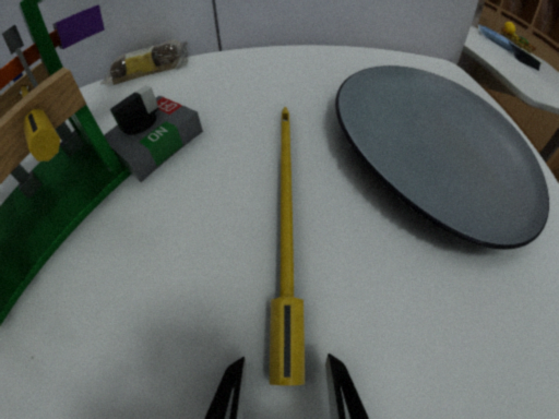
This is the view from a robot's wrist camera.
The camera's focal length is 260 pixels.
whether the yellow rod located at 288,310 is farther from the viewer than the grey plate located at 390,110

No.

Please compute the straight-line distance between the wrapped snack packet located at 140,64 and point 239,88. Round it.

16 centimetres.

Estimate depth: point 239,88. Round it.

24 centimetres.

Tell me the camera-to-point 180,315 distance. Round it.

12 centimetres.

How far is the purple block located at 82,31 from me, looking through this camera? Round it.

12 centimetres.

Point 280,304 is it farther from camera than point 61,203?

No.

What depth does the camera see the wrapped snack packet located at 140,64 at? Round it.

26 centimetres.

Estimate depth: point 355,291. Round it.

13 centimetres.

